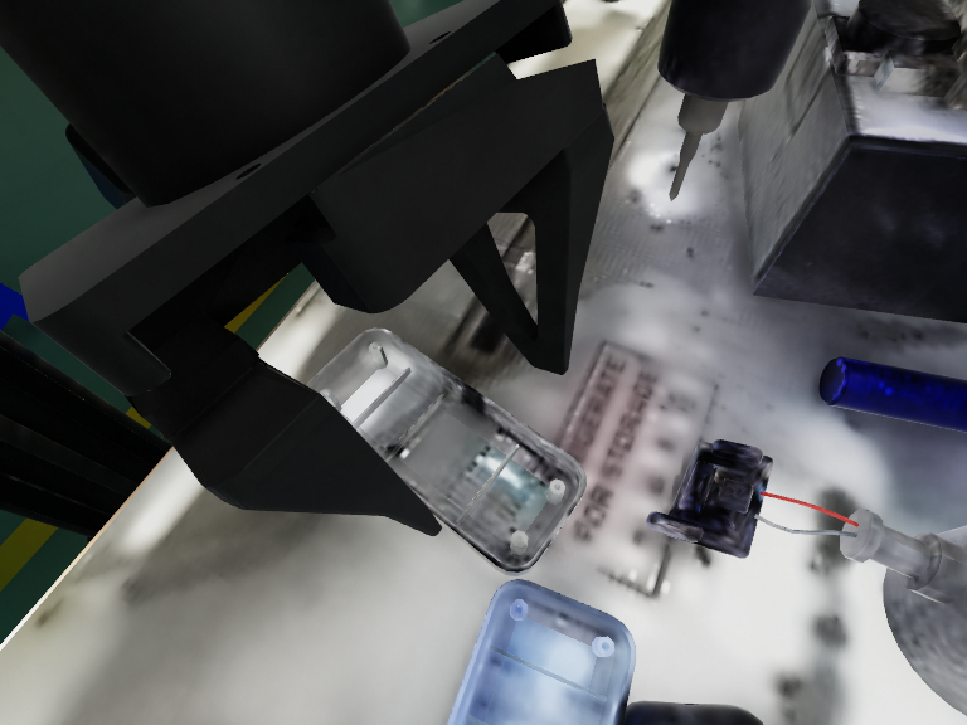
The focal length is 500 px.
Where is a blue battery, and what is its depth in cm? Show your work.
Position in the image: (938, 403)
Opposite edges: (890, 417), (900, 367)
Span in pixels = sqrt((900 - 890)**2 + (417 - 367)**2) = 51 px
True span ~ 1.8 cm
Distance = focal length * true span / span in pixels = 500 * 1.8 / 51 = 17.6 cm
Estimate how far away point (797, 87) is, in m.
0.203
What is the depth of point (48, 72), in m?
0.068
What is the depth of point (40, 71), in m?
0.068
